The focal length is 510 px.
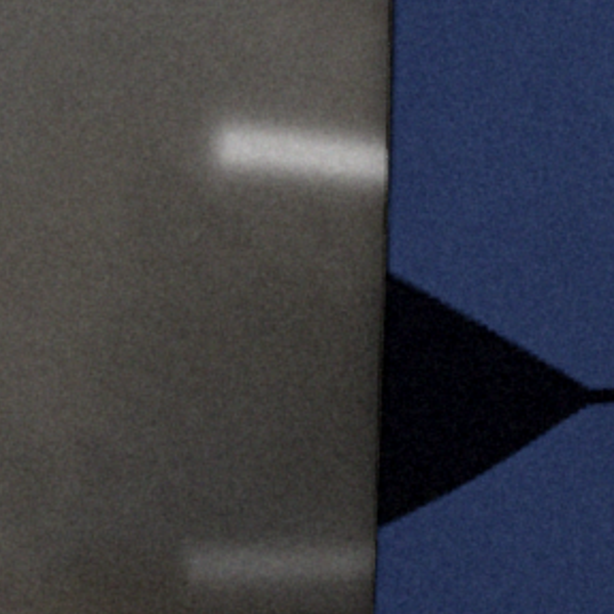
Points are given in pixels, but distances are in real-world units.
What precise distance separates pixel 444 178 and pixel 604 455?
8.3 cm

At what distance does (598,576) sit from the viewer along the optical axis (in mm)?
118

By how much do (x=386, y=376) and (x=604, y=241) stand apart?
0.062 meters

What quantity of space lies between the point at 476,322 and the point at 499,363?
0.037 ft

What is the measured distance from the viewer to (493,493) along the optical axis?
109 millimetres

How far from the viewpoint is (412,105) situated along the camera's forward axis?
98 mm

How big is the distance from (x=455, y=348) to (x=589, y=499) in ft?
0.204

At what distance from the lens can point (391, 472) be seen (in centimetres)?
10.6

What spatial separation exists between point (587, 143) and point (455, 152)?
3.5 centimetres

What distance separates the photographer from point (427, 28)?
9.7cm

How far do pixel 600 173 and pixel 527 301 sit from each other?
3.7 centimetres

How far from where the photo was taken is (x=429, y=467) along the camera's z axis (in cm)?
10.7

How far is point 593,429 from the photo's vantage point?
0.112m

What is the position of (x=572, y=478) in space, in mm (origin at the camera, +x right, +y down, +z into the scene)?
(68, 44, 113)

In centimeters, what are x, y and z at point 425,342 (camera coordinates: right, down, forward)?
(2.5, 0.7, 10.3)

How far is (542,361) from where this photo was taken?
108 mm

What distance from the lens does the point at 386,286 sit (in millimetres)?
103

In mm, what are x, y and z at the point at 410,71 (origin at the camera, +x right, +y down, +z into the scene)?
(20, -50, 97)
